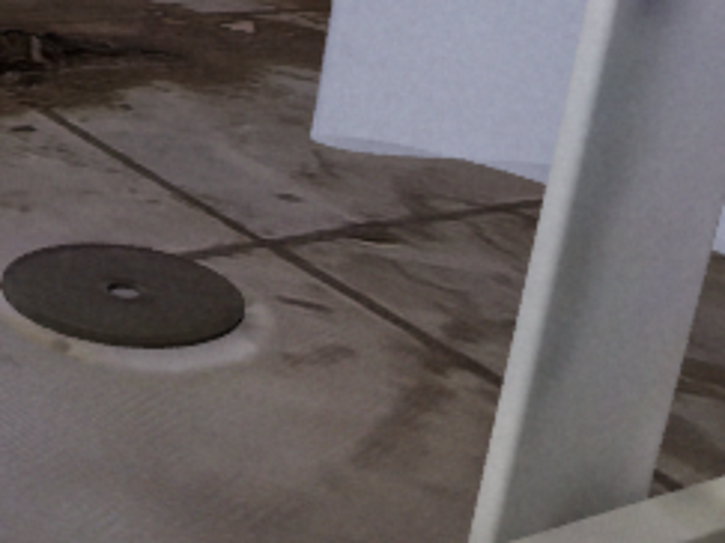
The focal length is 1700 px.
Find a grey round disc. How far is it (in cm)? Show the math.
Pixel: (64, 284)
Endpoints: (3, 278), (244, 313)
Span in the image = sqrt((244 - 3)**2 + (313 - 278)**2) = 244 px
Actual span ~ 8.3 cm
Depth = focal length * actual span / span in the image = 1700 * 8.3 / 244 = 57.8 cm
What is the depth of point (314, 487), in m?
0.479
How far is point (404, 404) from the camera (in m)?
0.537
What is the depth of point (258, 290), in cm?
60.8
